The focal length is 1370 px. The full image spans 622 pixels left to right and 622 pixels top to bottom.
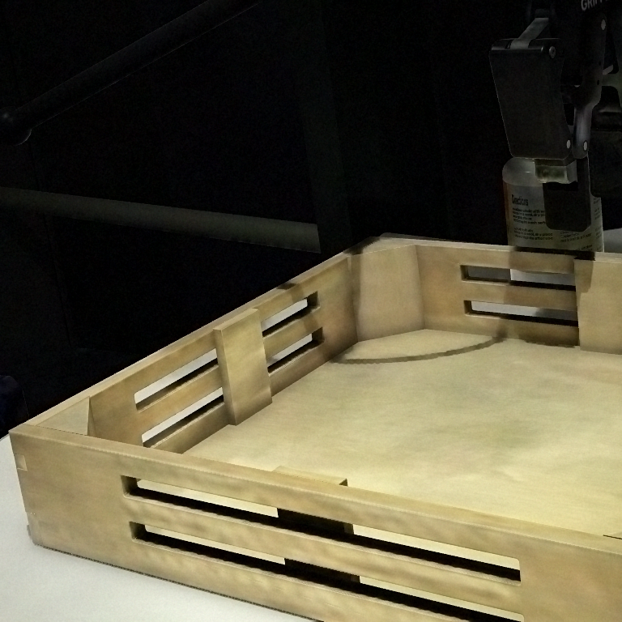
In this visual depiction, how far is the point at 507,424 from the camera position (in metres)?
0.645

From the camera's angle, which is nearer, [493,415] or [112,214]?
[493,415]

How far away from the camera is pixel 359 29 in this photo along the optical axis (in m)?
1.583

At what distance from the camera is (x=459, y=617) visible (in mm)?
471

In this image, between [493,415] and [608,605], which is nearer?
[608,605]

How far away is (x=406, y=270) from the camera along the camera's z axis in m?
0.771

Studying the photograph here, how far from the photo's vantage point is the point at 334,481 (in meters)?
0.494

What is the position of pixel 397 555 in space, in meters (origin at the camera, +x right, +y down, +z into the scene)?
(0.030, 0.085, 0.476)

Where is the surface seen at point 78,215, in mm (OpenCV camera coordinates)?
(-364, -149, 2140)

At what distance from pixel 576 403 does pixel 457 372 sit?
7.8 cm

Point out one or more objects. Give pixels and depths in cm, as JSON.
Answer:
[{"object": "wooden tray", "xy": [442, 493], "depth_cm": 58.7}]

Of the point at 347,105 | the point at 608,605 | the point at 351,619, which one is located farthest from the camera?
the point at 347,105

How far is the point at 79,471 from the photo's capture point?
56.2 centimetres

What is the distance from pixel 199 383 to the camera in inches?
26.30

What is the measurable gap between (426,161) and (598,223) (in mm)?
880

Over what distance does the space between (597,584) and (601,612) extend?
10 mm

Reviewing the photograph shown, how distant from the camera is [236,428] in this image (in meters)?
0.682

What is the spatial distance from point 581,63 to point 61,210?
1602 mm
